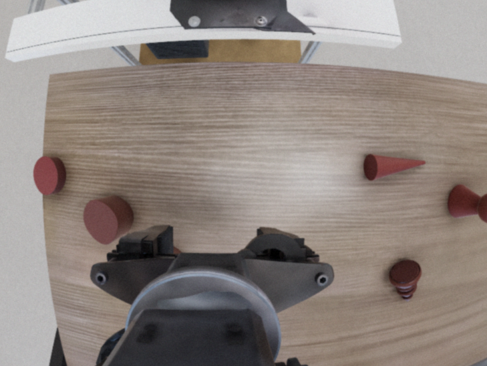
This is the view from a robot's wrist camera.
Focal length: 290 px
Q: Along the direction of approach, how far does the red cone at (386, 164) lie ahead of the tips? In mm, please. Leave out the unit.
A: 59
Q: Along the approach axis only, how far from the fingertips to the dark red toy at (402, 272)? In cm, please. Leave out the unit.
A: 6.5
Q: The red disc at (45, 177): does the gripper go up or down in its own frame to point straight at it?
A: up
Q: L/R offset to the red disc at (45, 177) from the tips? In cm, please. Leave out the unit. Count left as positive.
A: 17.8
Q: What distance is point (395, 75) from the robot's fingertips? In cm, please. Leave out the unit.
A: 24.7
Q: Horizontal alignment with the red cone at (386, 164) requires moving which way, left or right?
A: right
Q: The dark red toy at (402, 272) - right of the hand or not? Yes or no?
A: Yes.
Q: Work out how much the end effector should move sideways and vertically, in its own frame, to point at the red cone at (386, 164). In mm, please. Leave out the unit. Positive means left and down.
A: [-156, -50]
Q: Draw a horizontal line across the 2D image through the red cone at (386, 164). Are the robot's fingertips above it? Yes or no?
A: No.
